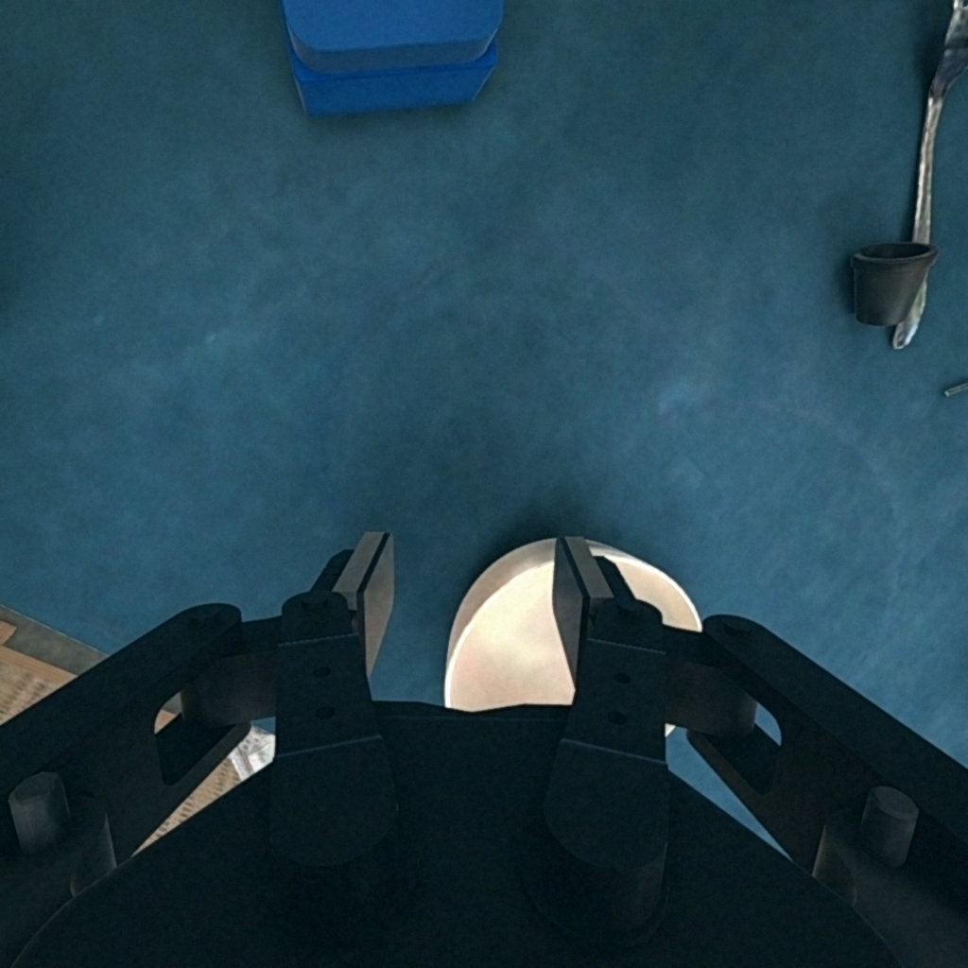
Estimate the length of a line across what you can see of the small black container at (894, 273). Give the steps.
Actual span ≈ 3.9 cm
Opposite edges: (894, 242), (894, 324)
Span in pixels = 324 - 242 = 82 px
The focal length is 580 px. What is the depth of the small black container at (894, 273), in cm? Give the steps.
Distance = focal length · actual span / span in pixels = 580 · 3.9 / 82 = 27.6 cm
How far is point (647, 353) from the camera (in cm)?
26.7
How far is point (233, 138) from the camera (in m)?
0.208
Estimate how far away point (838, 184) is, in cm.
26.0
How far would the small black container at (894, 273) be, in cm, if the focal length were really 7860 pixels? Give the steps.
Distance = focal length · actual span / span in pixels = 7860 · 3.9 / 82 = 373.8 cm
